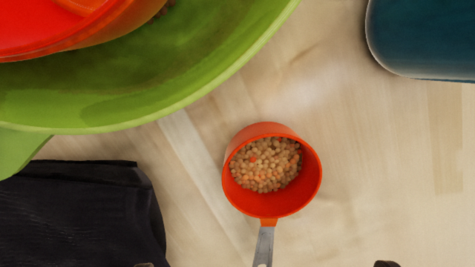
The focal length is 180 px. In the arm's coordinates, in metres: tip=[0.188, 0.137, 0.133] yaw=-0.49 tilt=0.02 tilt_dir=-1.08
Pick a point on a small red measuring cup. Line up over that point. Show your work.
Small red measuring cup: pixel (257, 166)
Spot straight below the gripper: (247, 161)
Gap right in the picture ≈ 0.008 m
Gap up in the picture ≈ -0.005 m
Picture right, in the arm's axes = (cos(yaw), sin(yaw)) = (cos(-0.49), sin(-0.49)) = (0.882, -0.471)
Picture up, in the arm's axes = (-sin(yaw), cos(yaw)) = (0.471, 0.882)
Move = gap right × picture right + gap up × picture up = 0.008 × (0.882, -0.471) + (-0.005) × (0.471, 0.882) = (0.005, -0.008) m
Goal = tip + move = (0.188, 0.137) + (0.005, -0.008) = (0.193, 0.129) m
Length of the move = √(0.005² + (-0.008)²) = 0.009 m
Lined up before moving (within 0.02 m)? 0.009 < 0.02, so yes
